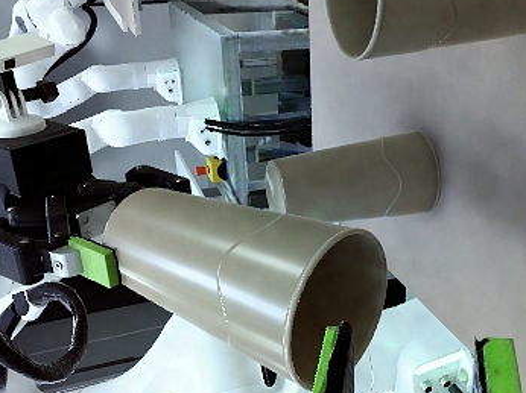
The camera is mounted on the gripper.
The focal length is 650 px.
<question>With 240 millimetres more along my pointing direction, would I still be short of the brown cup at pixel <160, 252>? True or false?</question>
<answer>False.</answer>
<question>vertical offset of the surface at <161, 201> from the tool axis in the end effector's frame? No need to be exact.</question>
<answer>Move the gripper 5 centimetres down.</answer>
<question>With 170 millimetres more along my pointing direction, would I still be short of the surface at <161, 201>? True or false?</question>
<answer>True.</answer>
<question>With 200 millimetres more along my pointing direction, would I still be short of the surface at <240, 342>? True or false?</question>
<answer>False.</answer>
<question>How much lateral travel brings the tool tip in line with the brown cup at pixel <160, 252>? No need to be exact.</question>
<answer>Close to 14 centimetres to the left.</answer>
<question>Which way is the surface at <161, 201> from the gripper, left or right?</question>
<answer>The surface at <161, 201>? left.</answer>
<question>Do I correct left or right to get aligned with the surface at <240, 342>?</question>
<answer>That's left.</answer>
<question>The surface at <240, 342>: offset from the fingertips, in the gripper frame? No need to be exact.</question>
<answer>It's 9 centimetres to the left, 10 centimetres down and 14 centimetres forward.</answer>
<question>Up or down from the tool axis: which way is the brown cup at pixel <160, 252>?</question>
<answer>Go down.</answer>
